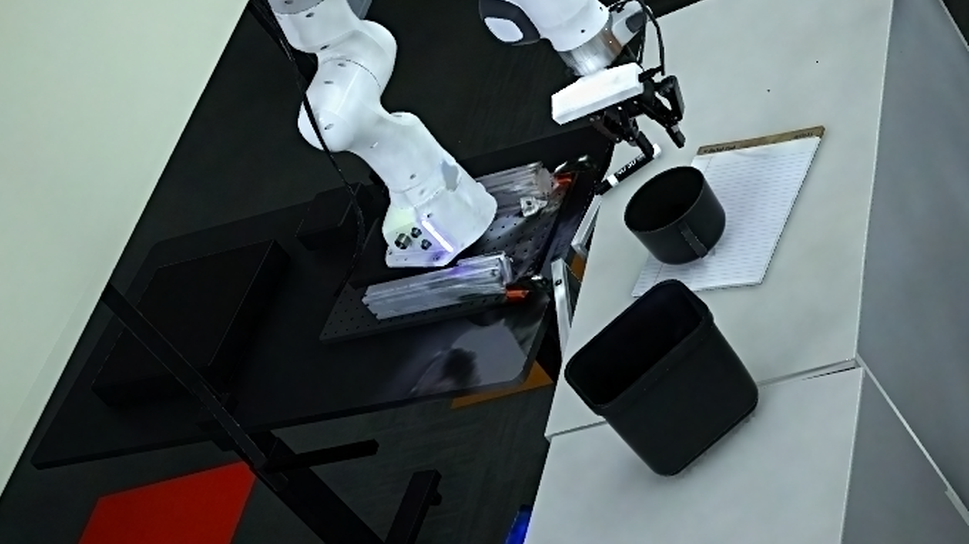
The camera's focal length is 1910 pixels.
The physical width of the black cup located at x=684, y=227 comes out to 0.4 feet.
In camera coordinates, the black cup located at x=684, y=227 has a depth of 8.5 feet.
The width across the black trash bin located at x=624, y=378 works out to 0.6 feet.
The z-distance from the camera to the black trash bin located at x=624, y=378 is 8.0 feet.
